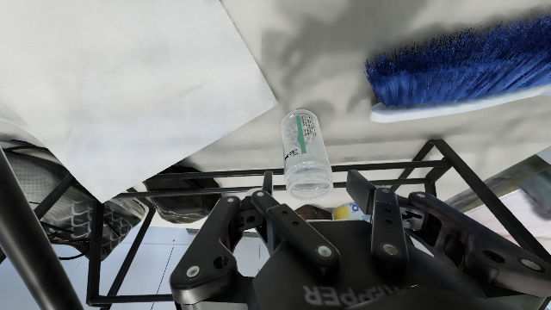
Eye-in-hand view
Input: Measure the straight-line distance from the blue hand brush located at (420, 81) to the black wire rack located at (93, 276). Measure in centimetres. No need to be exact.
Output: 48
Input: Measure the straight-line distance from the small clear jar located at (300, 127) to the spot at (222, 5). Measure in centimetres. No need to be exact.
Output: 13
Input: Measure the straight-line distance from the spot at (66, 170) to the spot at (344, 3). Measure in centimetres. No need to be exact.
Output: 43
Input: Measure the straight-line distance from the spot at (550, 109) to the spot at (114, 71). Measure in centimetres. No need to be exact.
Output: 51
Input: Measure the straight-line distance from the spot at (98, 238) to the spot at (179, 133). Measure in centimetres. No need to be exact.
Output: 23
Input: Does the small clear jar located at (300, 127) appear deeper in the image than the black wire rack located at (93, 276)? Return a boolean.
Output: false
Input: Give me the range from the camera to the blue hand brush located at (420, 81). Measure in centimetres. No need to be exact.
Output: 15
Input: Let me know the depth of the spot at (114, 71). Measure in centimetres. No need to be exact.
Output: 17
